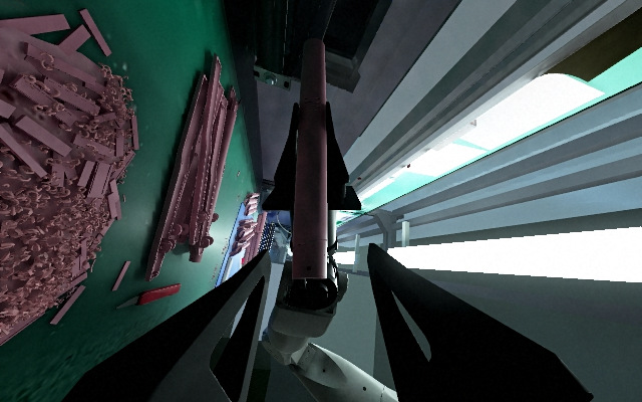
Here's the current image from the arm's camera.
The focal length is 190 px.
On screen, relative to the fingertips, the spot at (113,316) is lower.
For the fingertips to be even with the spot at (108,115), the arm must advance 7.5 cm.
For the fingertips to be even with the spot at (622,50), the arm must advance 12.5 cm.
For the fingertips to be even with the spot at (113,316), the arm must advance 4.7 cm.
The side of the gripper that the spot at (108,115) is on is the left.
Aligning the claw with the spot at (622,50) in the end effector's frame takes 27.5 cm to the right and 12.0 cm up.
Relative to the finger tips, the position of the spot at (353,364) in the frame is lower.
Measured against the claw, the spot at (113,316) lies left.
